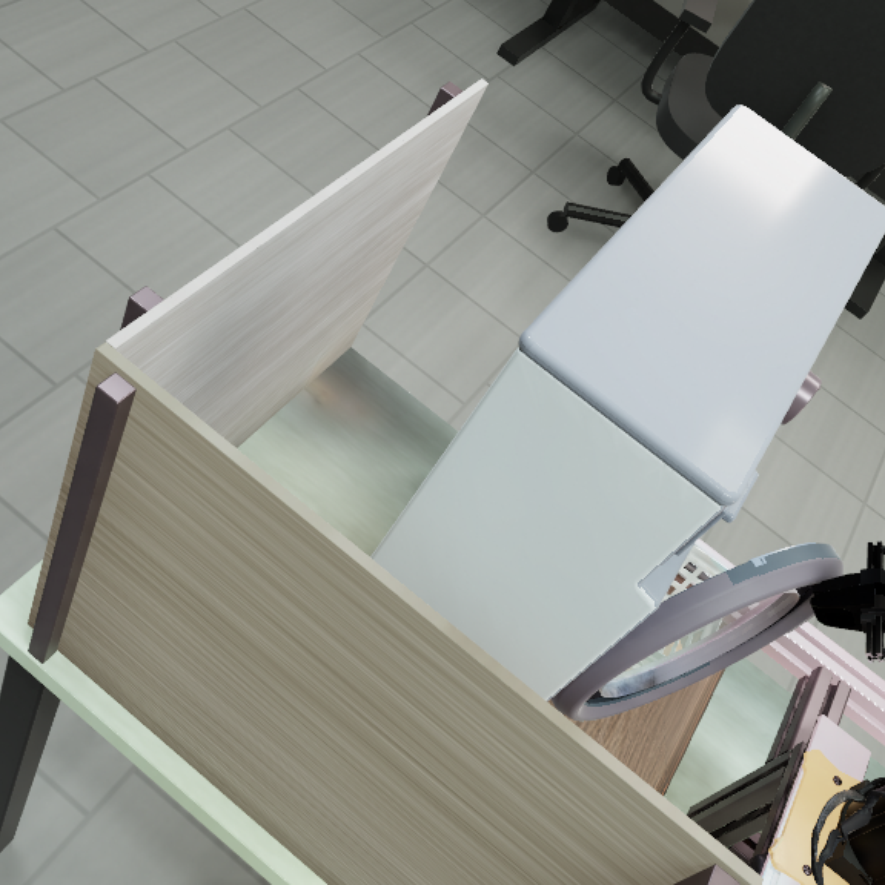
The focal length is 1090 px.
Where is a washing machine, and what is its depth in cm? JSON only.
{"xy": [506, 538], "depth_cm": 67.5}
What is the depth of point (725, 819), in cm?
109.8
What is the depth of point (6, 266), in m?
2.244
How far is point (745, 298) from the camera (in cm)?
67.6
